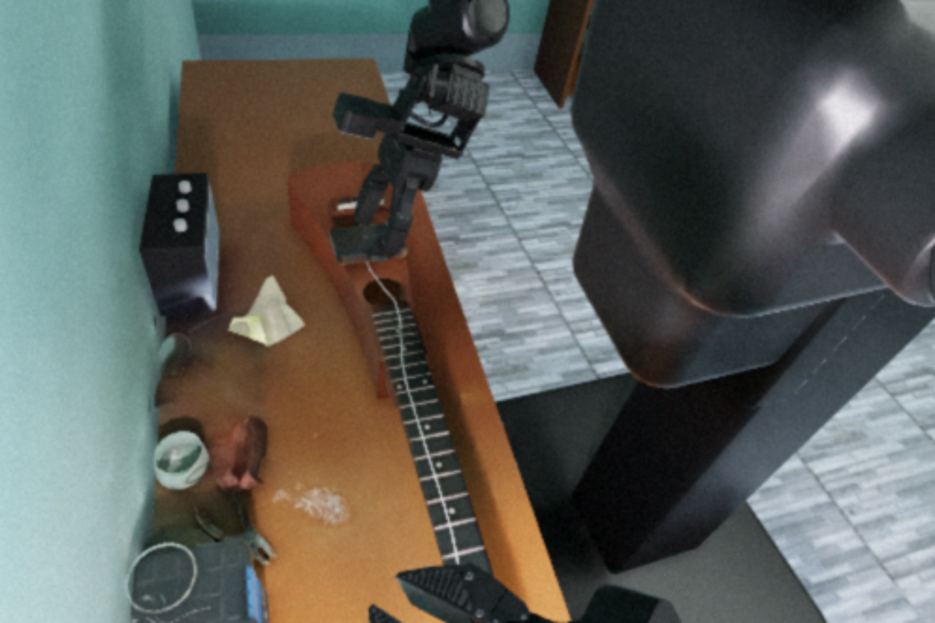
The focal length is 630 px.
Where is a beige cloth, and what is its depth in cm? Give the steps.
Location: (260, 322)
Edges: (238, 333), (287, 301)
Size in pixels = sqrt((287 - 238)^2 + (333 - 301)^2) = 59 px
Physical size: about 8.9 cm
Depth = focal length * physical size / size in pixels = 630 * 8.9 / 59 = 95.0 cm
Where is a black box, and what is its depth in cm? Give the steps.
Location: (177, 213)
Edges: (179, 173), (179, 316)
Size in pixels = 316 - 173 = 143 px
Physical size: about 21.0 cm
Depth = focal length * physical size / size in pixels = 630 * 21.0 / 143 = 92.5 cm
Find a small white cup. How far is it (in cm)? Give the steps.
Location: (181, 467)
Edges: (172, 434), (189, 487)
Size in pixels = sqrt((189 - 172)^2 + (487 - 434)^2) = 56 px
Physical size: about 6.7 cm
Depth = focal length * physical size / size in pixels = 630 * 6.7 / 56 = 75.4 cm
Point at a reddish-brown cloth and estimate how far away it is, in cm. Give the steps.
Location: (241, 448)
Edges: (211, 463), (266, 447)
Size in pixels = sqrt((266 - 211)^2 + (463 - 447)^2) = 57 px
Physical size: about 6.8 cm
Depth = focal length * physical size / size in pixels = 630 * 6.8 / 57 = 75.2 cm
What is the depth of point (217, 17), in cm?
240.9
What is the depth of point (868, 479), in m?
1.575
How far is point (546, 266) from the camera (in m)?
1.989
